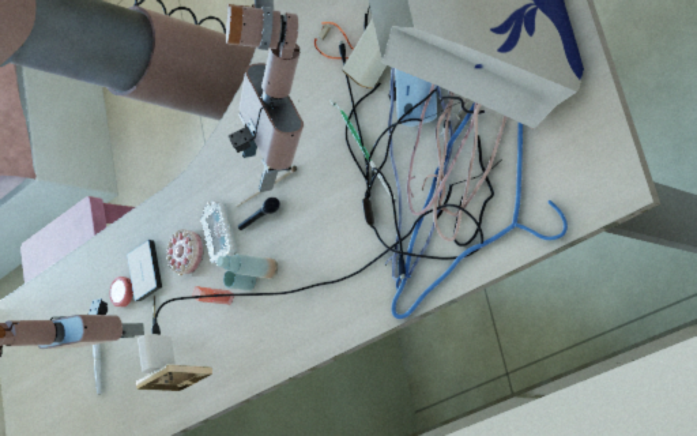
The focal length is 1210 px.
How long is the rectangular palette at (x=146, y=255) please? In m, please. Just the number.
=> 0.10
Of the white wall charger at (x=151, y=361) and the rectangular palette at (x=146, y=255), which one is farther from the camera?
=> rectangular palette
Estimate the distance that separates the white wall charger at (x=151, y=361) and the ornate silver case at (x=222, y=239). In m, please. Just the number.
=> 0.37
Width of the white wall charger at (x=151, y=361) please. In m, please. Just the number.
=> 0.05
